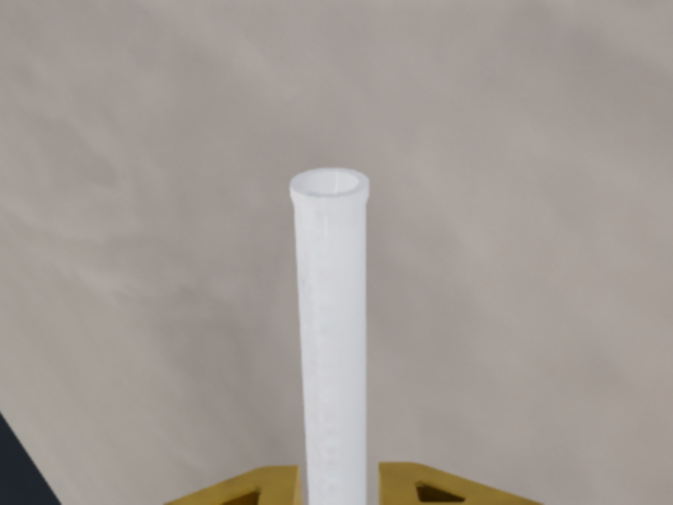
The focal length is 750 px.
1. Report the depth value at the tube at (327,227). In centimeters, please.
about 6.8 cm
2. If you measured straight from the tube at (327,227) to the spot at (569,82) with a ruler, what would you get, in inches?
about 3.4 in
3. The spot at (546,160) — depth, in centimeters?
about 14.4 cm
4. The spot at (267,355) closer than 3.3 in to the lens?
no
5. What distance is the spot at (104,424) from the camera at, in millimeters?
about 262 mm
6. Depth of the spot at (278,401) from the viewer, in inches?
about 8.2 in
